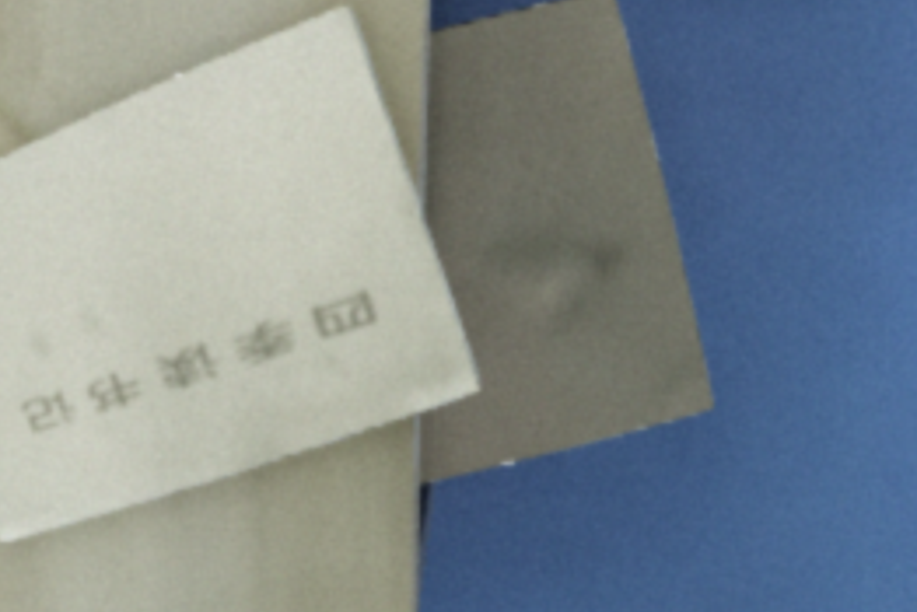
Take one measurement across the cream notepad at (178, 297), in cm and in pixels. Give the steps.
Real size ≈ 12.5 cm
Opposite edges: (112, 105), (238, 471)
Size in pixels = √((238 - 112)² + (471 - 105)²) = 387 px
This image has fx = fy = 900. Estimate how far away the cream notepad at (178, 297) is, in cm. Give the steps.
Depth = focal length × real size / size in pixels = 900 × 12.5 / 387 = 29.1 cm
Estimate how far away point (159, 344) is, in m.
0.276
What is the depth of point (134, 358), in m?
0.276
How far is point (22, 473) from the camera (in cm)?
27.9
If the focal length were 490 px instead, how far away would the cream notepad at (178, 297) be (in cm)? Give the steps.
Depth = focal length × real size / size in pixels = 490 × 12.5 / 387 = 15.8 cm
